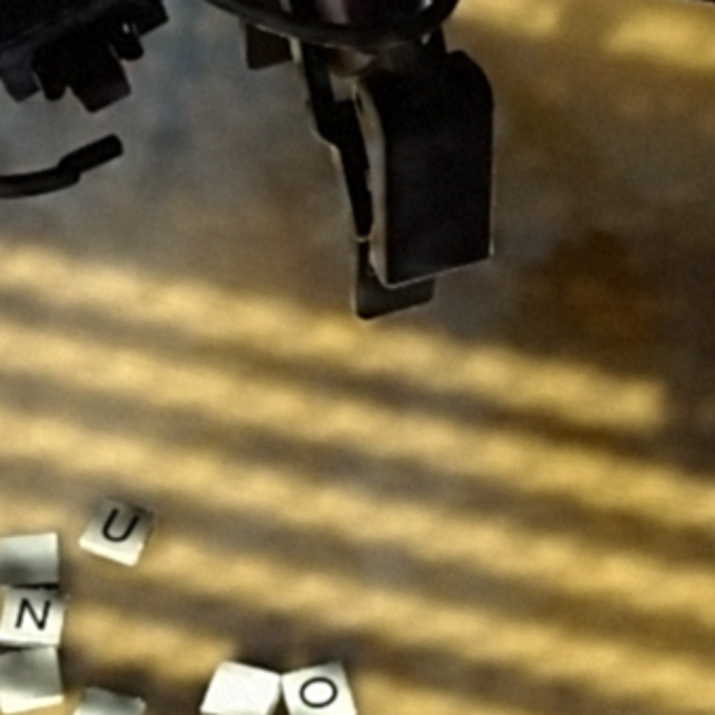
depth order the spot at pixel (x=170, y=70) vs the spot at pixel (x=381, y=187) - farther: spot at pixel (x=170, y=70)
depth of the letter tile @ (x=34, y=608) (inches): 40.5
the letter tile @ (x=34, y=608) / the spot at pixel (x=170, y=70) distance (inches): 8.8
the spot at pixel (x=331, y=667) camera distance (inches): 39.9
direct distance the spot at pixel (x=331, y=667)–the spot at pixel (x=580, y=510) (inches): 3.8
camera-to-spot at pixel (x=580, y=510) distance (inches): 41.4
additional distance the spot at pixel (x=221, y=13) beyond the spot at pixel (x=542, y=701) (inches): 6.8
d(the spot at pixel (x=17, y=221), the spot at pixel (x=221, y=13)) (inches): 4.4
